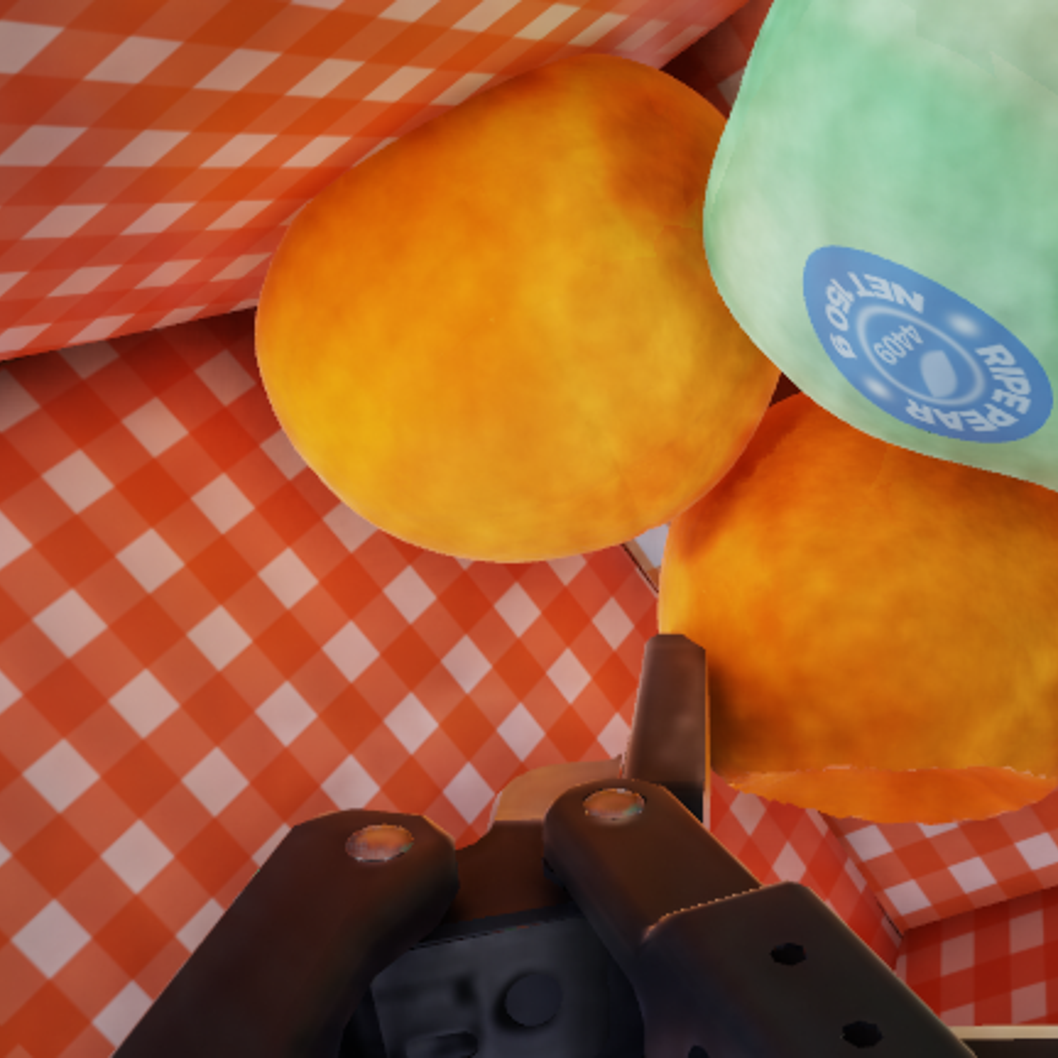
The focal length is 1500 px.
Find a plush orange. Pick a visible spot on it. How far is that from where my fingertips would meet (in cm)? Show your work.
Where the fingertips would meet: at (981, 692), depth: about 17.5 cm
Plush orange: at (478, 295), depth: about 13.6 cm
Forward = object depth - fingertip depth = 13.6 - 17.5 = -3.9 cm
Right of the fingertips: about -5.2 cm
Down from the fingertips: about -4.0 cm
Distance = sqrt(forward^2 + right^2 + down^2) = sqrt((-3.9)^2 + (-5.2)^2 + (-4.0)^2) = 7.6 cm
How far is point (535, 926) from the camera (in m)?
0.12
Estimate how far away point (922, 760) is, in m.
0.15
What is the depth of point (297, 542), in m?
0.17
